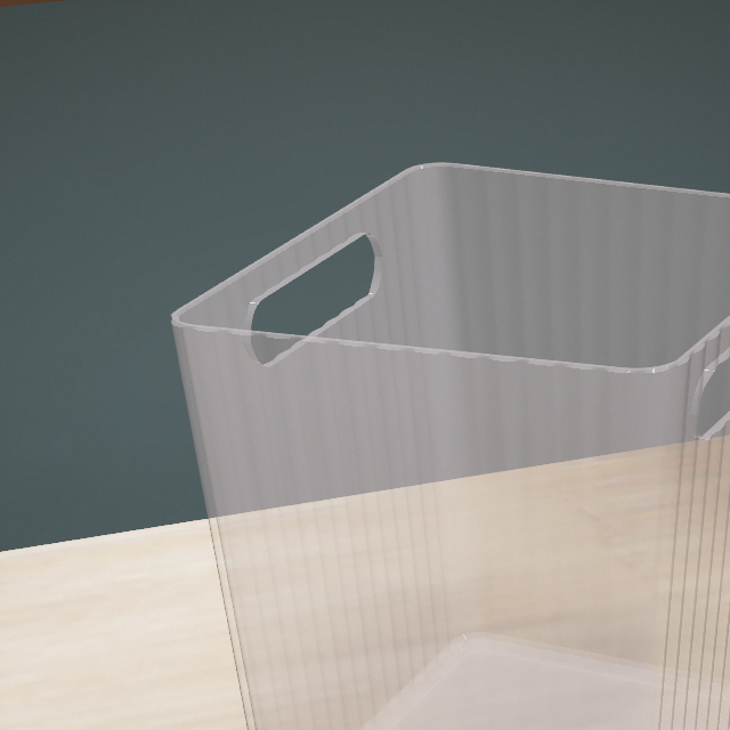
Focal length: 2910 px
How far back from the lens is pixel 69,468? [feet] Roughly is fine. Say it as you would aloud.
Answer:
Eight feet
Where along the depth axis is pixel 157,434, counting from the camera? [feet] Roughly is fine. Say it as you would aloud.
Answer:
Eight feet
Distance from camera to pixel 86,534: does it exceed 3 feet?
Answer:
Yep
